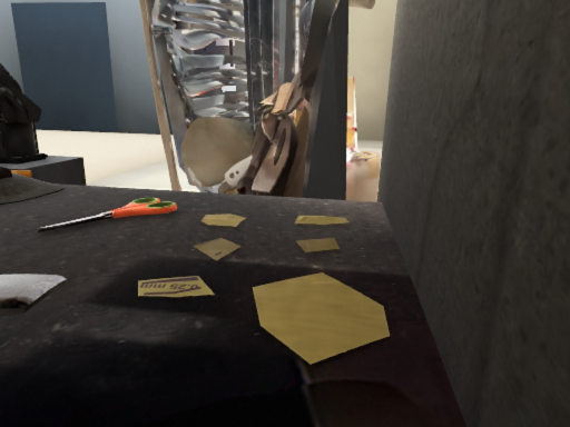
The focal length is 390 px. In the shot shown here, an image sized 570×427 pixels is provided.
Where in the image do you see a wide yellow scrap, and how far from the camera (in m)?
[334,320], 0.182 m

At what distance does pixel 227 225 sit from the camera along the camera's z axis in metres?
0.322

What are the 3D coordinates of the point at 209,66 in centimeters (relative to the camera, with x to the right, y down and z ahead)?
(-15.8, -31.0, 81.1)

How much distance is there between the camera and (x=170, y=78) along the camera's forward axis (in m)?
0.782

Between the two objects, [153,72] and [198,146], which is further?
[198,146]

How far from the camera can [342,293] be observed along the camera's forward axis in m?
0.210

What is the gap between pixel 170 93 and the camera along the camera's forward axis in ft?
2.567

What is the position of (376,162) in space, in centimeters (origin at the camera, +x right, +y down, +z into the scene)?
(24.7, -13.6, 103.9)

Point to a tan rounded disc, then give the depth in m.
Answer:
(225,145), 0.823 m

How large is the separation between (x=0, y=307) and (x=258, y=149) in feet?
2.180

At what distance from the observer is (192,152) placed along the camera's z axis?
0.812m

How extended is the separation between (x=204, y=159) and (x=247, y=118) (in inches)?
7.03

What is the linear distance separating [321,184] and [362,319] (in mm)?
503

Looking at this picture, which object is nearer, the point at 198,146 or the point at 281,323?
the point at 281,323

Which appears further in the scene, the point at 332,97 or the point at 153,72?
the point at 153,72

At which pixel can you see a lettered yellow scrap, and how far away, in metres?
(161, 288), 0.211 metres

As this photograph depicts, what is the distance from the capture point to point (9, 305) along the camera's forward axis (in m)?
0.088

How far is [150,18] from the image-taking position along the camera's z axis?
0.714 metres

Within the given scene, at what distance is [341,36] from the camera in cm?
61.9

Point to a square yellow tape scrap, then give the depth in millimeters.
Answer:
(332, 246), 281 millimeters

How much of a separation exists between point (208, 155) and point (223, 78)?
7.03 inches
